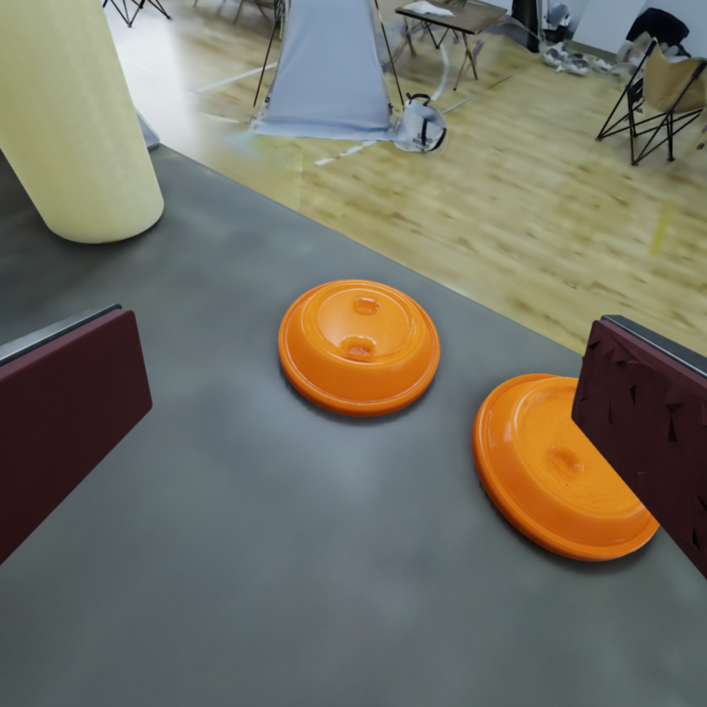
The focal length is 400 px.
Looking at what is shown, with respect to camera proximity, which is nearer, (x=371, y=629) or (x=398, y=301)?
(x=371, y=629)

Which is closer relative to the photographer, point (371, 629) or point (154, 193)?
point (371, 629)

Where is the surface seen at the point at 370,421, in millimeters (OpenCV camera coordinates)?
(9, 33, 201)

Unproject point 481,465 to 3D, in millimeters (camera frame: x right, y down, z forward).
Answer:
(59, 52, 186)

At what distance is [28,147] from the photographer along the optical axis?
0.670 ft

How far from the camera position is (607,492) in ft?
0.560

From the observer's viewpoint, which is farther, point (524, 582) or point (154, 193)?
point (154, 193)

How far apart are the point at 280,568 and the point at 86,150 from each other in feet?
0.751

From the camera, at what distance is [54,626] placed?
0.145 m

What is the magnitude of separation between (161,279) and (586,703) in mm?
278

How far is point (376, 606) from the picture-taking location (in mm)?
156

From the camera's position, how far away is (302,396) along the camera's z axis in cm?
20.6

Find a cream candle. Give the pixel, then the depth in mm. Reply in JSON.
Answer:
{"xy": [44, 63], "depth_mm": 179}

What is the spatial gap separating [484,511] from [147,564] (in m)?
0.139

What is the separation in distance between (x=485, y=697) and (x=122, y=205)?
0.298m

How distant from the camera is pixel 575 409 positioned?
0.256ft

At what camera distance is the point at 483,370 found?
0.741 ft

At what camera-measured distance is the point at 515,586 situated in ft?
0.538
